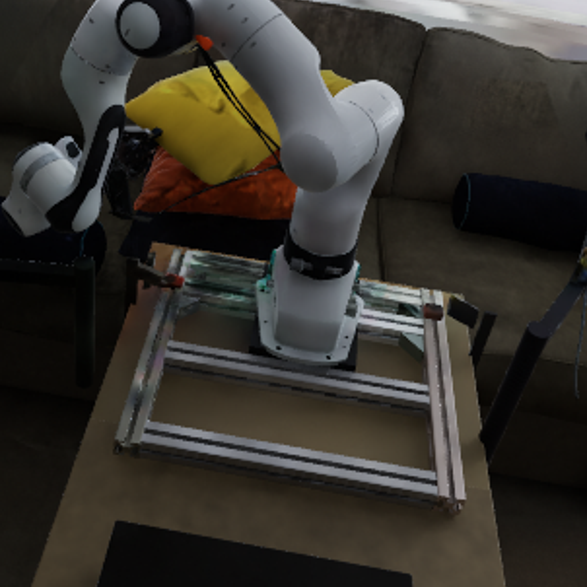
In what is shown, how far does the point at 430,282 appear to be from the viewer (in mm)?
1975

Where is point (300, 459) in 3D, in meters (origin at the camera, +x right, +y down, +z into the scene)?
(0.008, 0.231, 1.198)

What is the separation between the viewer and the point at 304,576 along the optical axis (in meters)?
1.007

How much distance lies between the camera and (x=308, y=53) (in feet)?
3.733

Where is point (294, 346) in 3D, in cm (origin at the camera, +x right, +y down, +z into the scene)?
(0.1, 8.2, 130.9)

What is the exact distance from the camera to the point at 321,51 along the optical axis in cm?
207.5

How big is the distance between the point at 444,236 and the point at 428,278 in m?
0.185

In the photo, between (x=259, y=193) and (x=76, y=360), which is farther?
(x=259, y=193)

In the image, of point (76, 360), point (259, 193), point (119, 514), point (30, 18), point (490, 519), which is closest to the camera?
point (119, 514)

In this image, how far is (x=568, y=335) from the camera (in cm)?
189.0

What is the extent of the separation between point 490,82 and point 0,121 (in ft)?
4.343

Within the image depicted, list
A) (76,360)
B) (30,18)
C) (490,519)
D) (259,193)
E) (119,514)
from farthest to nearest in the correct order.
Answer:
(30,18)
(259,193)
(76,360)
(490,519)
(119,514)

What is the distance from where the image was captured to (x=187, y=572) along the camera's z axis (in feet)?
3.232

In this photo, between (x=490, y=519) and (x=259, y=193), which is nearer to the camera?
(x=490, y=519)

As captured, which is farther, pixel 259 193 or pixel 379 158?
pixel 259 193

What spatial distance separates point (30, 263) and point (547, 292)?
4.167 feet

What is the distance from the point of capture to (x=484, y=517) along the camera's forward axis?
3.985 feet

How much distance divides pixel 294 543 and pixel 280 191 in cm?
77.3

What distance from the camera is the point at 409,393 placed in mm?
1307

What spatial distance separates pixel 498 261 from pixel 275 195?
0.672 m

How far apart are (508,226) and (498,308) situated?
261 millimetres

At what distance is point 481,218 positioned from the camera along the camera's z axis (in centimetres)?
207.4

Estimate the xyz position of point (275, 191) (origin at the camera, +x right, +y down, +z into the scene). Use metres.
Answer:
(-0.038, -0.214, 1.690)
